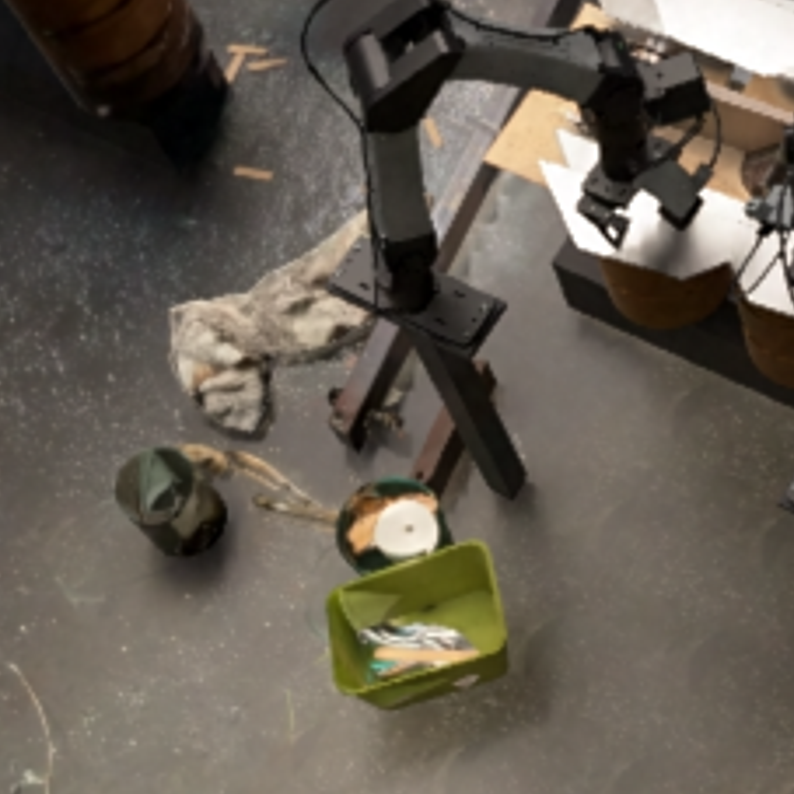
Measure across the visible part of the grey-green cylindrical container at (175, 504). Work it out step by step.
Actual span ≈ 16.0 cm
Edge pixels: (129, 458), (212, 541)
Apparent span = sqrt((212 - 129)^2 + (541 - 458)^2) = 117 px
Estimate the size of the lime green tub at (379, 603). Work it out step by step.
Actual span ≈ 24.7 cm
Edge pixels: (332, 659), (499, 604)
Apparent span = sqrt((499 - 332)^2 + (659 - 604)^2) = 176 px
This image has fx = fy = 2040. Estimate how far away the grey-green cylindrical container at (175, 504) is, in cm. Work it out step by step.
Distance = focal length * actual span / apparent span = 2040 * 16.0 / 117 = 279.0 cm
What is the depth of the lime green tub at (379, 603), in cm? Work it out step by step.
Distance = focal length * actual span / apparent span = 2040 * 24.7 / 176 = 286.3 cm
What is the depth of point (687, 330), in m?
2.808
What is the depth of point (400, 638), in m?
2.761
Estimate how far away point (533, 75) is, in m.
2.087
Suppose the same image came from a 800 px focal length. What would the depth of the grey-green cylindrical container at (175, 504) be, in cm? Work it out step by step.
Distance = focal length * actual span / apparent span = 800 * 16.0 / 117 = 109.4 cm
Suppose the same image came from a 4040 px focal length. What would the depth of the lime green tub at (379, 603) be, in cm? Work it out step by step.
Distance = focal length * actual span / apparent span = 4040 * 24.7 / 176 = 567.0 cm
